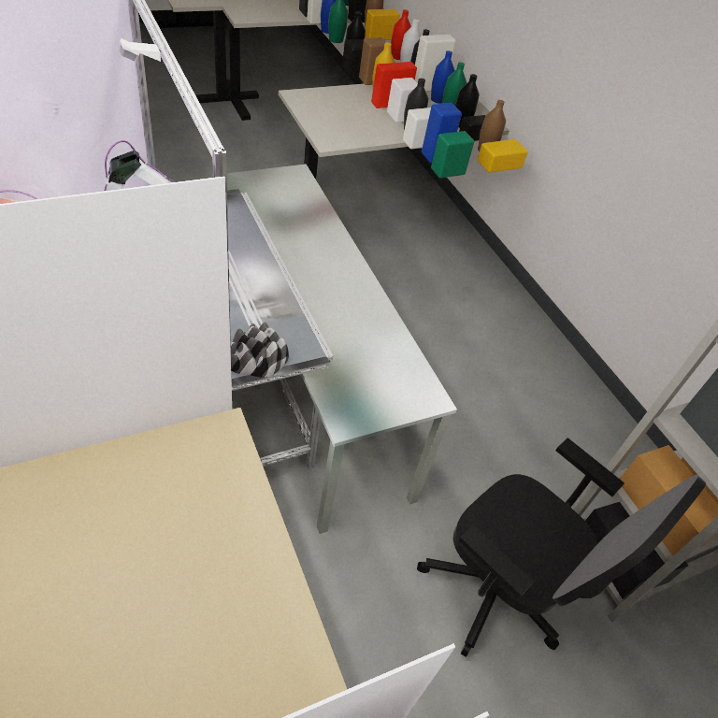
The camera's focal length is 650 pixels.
> Pixel (423, 267) closer than the checked cloth located at (250, 347)?
1) Yes
2) No
2
> Find the depth of pixel (95, 366).
1) 13.7 ft
2) 6.3 ft
2
> Given pixel (15, 570) and pixel (322, 135), return the one farther from the camera.
1) pixel (322, 135)
2) pixel (15, 570)
1
